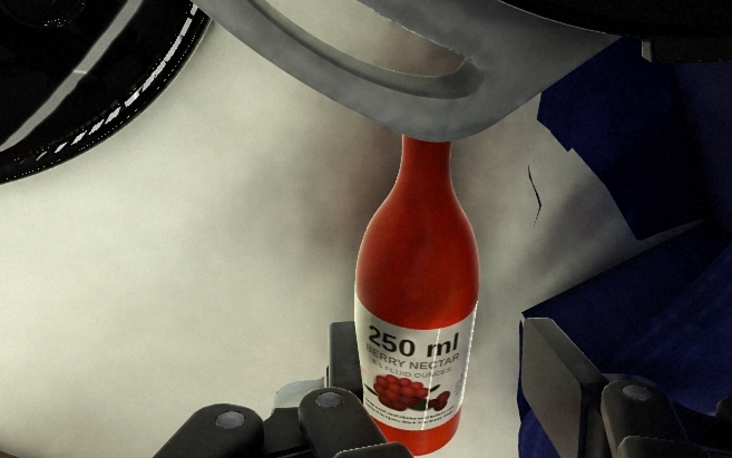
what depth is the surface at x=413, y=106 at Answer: 2.8 in
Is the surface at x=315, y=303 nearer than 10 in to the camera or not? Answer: yes
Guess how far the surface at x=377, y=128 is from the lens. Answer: 6.4 in
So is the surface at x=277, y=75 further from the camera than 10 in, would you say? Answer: no
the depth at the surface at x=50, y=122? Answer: 4.9 in
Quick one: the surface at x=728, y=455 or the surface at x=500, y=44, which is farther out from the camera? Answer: the surface at x=728, y=455
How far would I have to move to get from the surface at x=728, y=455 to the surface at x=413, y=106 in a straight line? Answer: 3.5 in
